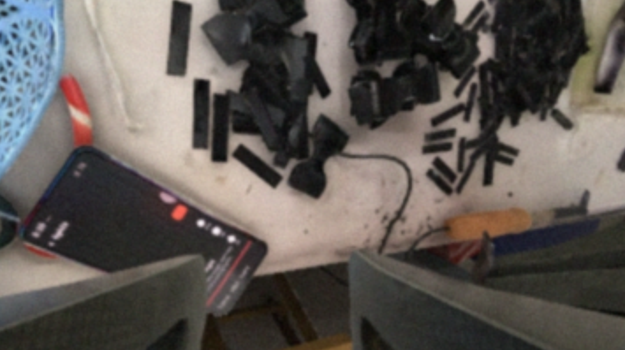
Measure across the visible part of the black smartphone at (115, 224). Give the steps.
Actual size ~ 15.5 cm
Edges: (47, 187), (239, 294)
Size in pixels = sqrt((239 - 47)**2 + (294 - 187)**2) = 220 px
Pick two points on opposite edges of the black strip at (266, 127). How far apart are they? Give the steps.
Actual size ~ 5.0 cm
Edges: (250, 89), (277, 151)
Size in pixels = sqrt((277 - 250)**2 + (151 - 89)**2) = 68 px
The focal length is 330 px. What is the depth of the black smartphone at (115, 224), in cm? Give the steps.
Depth = focal length * actual size / size in pixels = 330 * 15.5 / 220 = 23.2 cm
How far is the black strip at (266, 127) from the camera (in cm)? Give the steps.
Depth = focal length * actual size / size in pixels = 330 * 5.0 / 68 = 24.3 cm
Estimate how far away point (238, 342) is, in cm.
111.3
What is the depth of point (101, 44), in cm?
20.9
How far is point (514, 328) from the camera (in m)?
0.02
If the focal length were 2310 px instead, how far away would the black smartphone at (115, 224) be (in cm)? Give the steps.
Depth = focal length * actual size / size in pixels = 2310 * 15.5 / 220 = 162.8 cm
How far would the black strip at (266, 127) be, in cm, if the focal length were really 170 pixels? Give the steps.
Depth = focal length * actual size / size in pixels = 170 * 5.0 / 68 = 12.5 cm
